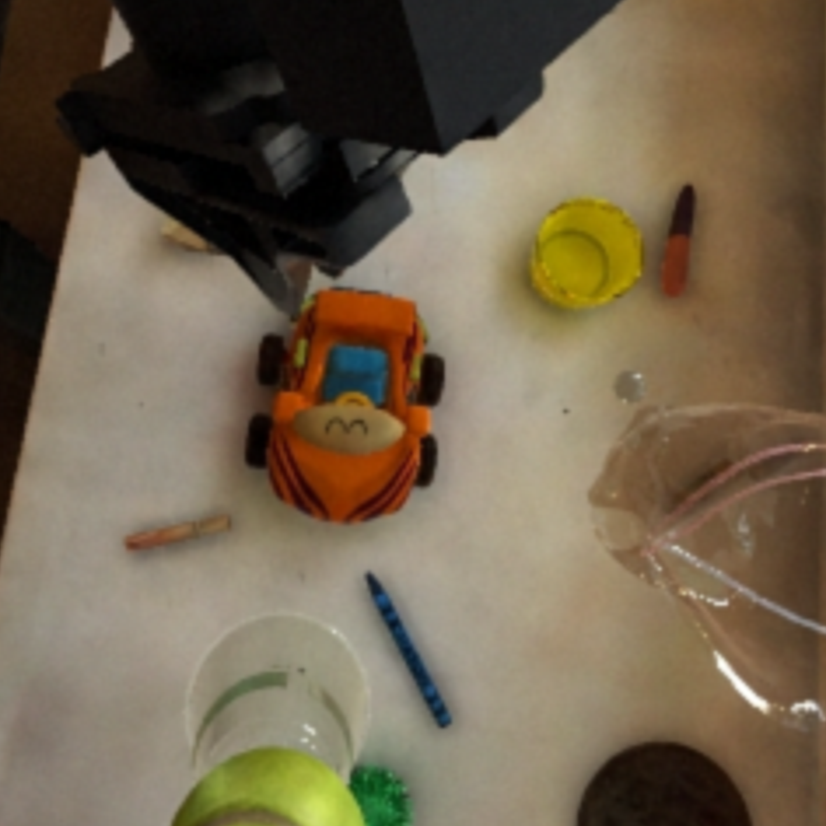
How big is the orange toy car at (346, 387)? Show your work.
Real span ≈ 11.2 cm
Edge pixels: (334, 524), (355, 290)
Apparent span = √((355 - 334)² + (524 - 290)²) = 235 px
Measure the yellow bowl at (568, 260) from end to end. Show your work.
Real span ≈ 6.4 cm
Edge pixels: (586, 196), (586, 308)
Apparent span = 308 - 196 = 112 px
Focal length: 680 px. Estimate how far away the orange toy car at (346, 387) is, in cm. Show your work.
Distance from the camera = focal length · real span / apparent span = 680 · 11.2 / 235 = 32.4 cm
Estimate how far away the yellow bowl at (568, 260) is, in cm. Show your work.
Distance from the camera = focal length · real span / apparent span = 680 · 6.4 / 112 = 38.9 cm
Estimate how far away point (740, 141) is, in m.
0.421
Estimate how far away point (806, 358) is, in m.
0.402
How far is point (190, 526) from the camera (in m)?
0.351
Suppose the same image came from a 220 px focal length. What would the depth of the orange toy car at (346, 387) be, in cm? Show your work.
Distance from the camera = focal length · real span / apparent span = 220 · 11.2 / 235 = 10.5 cm
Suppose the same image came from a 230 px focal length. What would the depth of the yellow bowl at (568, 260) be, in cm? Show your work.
Distance from the camera = focal length · real span / apparent span = 230 · 6.4 / 112 = 13.1 cm
